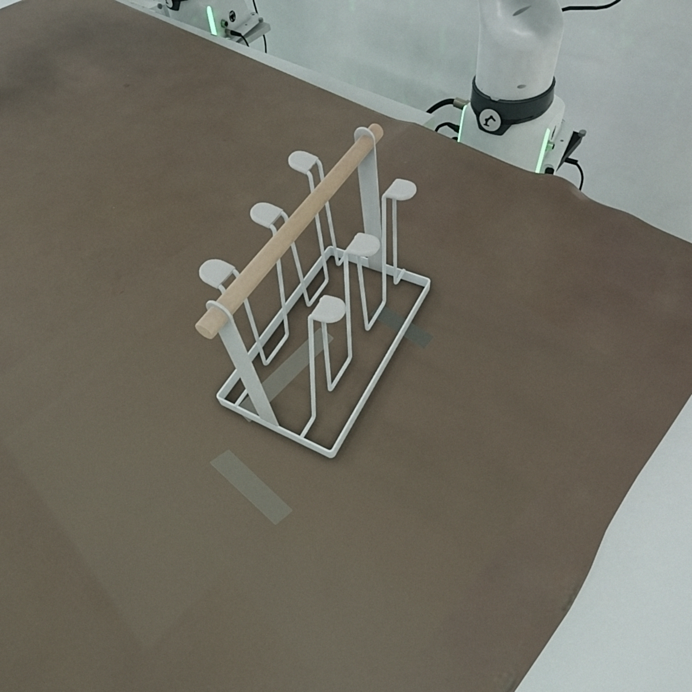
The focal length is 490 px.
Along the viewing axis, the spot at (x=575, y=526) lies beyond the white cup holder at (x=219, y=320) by 8.2 cm.
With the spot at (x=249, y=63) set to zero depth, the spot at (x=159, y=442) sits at -43.7 cm.
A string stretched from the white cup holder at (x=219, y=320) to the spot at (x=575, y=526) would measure 32.9 cm.
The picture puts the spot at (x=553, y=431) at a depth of 45.3 cm.
